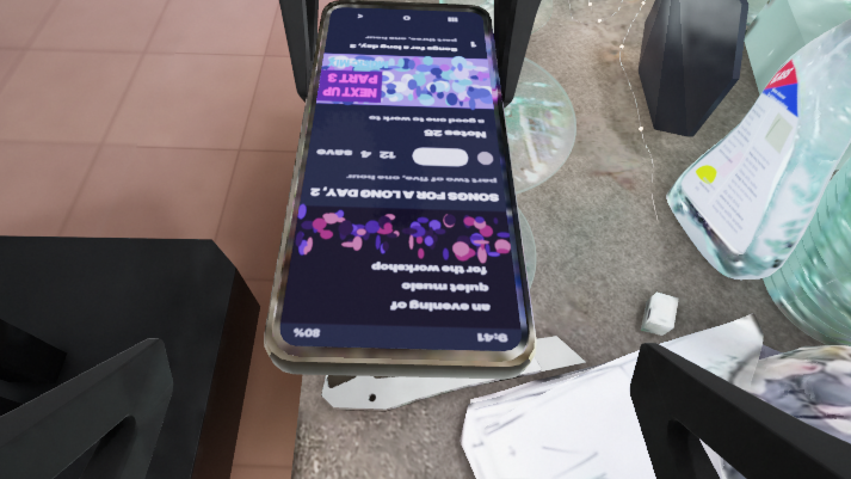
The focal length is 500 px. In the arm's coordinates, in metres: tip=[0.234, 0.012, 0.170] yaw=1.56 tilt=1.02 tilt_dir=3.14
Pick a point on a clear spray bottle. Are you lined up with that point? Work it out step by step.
Clear spray bottle: at (748, 185)
Spot straight below the gripper: (398, 468)
Error right in the picture ≈ 0.243 m
Error up in the picture ≈ 0.171 m
Picture right, in the arm's axes = (cos(yaw), sin(yaw)) = (cos(1.56), sin(1.56)) = (0.011, 1.000)
Picture up, in the arm's axes = (-sin(yaw), cos(yaw)) = (-1.000, 0.011)
Move = error right × picture right + error up × picture up = 0.243 × (0.011, 1.000) + 0.171 × (-1.000, 0.011) = (-0.168, 0.245) m
New position = tip + move = (0.234, 0.012) + (-0.168, 0.245) = (0.066, 0.257) m
Length of the move = √((-0.168)² + 0.245²) = 0.297 m
Lined up (within 0.02 m)? 0.297 ≥ 0.02, so no
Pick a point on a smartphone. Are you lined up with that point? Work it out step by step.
Smartphone: at (398, 120)
Spot straight below the gripper: (398, 468)
Error right in the picture ≈ -0.002 m
Error up in the picture ≈ 0.091 m
Picture right, in the arm's axes = (cos(yaw), sin(yaw)) = (cos(1.56), sin(1.56)) = (0.011, 1.000)
Picture up, in the arm's axes = (-sin(yaw), cos(yaw)) = (-1.000, 0.011)
Move = error right × picture right + error up × picture up = -0.002 × (0.011, 1.000) + 0.091 × (-1.000, 0.011) = (-0.091, -0.001) m
New position = tip + move = (0.234, 0.012) + (-0.091, -0.001) = (0.143, 0.011) m
Length of the move = √((-0.091)² + (-0.001)²) = 0.091 m
Lined up (within 0.02 m)? 0.091 ≥ 0.02, so no
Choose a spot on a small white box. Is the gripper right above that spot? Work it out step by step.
Small white box: at (660, 321)
Spot straight below the gripper: (398, 468)
Error right in the picture ≈ 0.183 m
Error up in the picture ≈ 0.091 m
Picture right, in the arm's axes = (cos(yaw), sin(yaw)) = (cos(1.56), sin(1.56)) = (0.011, 1.000)
Picture up, in the arm's axes = (-sin(yaw), cos(yaw)) = (-1.000, 0.011)
Move = error right × picture right + error up × picture up = 0.183 × (0.011, 1.000) + 0.091 × (-1.000, 0.011) = (-0.089, 0.184) m
New position = tip + move = (0.234, 0.012) + (-0.089, 0.184) = (0.145, 0.196) m
Length of the move = √((-0.089)² + 0.184²) = 0.204 m
Lined up (within 0.02 m)? 0.204 ≥ 0.02, so no
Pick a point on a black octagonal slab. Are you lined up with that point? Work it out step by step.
Black octagonal slab: at (696, 56)
Spot straight below the gripper: (398, 468)
Error right in the picture ≈ 0.241 m
Error up in the picture ≈ 0.294 m
Picture right, in the arm's axes = (cos(yaw), sin(yaw)) = (cos(1.56), sin(1.56)) = (0.011, 1.000)
Picture up, in the arm's axes = (-sin(yaw), cos(yaw)) = (-1.000, 0.011)
Move = error right × picture right + error up × picture up = 0.241 × (0.011, 1.000) + 0.294 × (-1.000, 0.011) = (-0.291, 0.244) m
New position = tip + move = (0.234, 0.012) + (-0.291, 0.244) = (-0.057, 0.256) m
Length of the move = √((-0.291)² + 0.244²) = 0.380 m
Lined up (within 0.02 m)? 0.380 ≥ 0.02, so no
